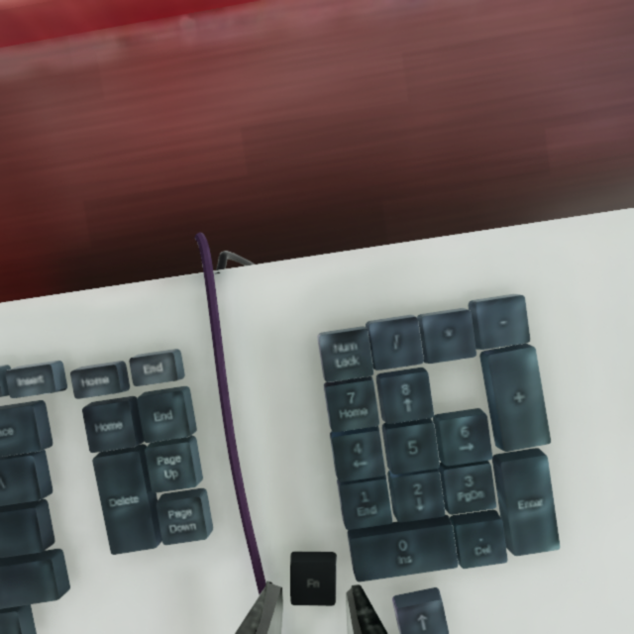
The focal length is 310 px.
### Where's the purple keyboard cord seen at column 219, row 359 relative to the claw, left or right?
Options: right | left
left

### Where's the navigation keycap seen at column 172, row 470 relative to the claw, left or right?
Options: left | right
left

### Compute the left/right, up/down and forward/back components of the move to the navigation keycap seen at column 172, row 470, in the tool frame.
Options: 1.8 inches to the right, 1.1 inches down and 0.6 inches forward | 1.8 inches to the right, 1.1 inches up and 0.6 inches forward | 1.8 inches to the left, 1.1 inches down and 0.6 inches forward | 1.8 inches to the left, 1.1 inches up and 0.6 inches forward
1.8 inches to the left, 1.1 inches up and 0.6 inches forward

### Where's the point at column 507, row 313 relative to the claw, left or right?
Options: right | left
right

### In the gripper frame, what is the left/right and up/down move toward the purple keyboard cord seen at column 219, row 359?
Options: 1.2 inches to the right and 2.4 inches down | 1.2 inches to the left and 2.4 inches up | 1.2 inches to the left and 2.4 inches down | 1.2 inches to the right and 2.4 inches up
1.2 inches to the left and 2.4 inches up

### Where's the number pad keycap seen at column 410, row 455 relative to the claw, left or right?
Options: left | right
right

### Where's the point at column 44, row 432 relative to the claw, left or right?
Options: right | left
left

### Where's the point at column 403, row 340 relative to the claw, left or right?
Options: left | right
right

